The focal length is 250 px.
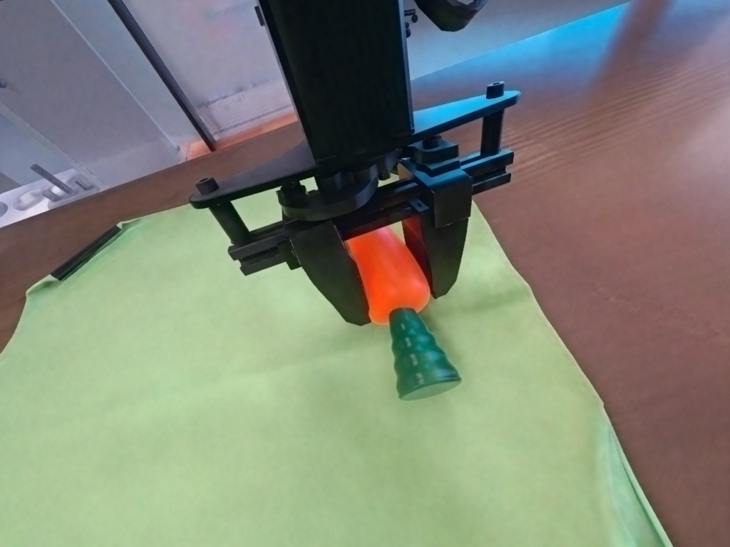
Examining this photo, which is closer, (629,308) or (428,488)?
(428,488)

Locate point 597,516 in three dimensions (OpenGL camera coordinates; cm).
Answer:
(7.0, -7.3, -7.5)

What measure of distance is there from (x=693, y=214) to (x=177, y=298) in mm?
281

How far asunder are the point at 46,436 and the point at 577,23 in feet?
1.69

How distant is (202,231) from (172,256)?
0.03m

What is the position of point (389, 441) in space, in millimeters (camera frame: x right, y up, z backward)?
(9, -64, -94)

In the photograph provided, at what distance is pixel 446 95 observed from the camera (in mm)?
224

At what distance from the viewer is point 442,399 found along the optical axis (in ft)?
0.32

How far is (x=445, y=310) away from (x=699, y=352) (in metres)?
0.09

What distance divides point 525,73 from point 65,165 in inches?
55.07

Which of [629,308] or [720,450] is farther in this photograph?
[629,308]

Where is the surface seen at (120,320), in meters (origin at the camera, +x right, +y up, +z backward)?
(-0.145, -0.028, -0.148)

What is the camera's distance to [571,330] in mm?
106

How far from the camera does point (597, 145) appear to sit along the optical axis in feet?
0.53

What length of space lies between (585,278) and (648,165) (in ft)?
0.31

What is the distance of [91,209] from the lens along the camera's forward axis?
8.86 inches

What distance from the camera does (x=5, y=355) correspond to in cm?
14.8

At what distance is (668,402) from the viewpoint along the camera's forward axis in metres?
0.09

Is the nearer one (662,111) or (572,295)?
(572,295)

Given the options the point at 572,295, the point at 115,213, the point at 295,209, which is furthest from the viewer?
the point at 115,213

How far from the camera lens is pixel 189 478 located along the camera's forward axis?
99mm

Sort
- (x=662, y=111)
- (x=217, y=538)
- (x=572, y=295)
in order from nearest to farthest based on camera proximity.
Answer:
1. (x=217, y=538)
2. (x=572, y=295)
3. (x=662, y=111)

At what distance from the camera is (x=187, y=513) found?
93 mm
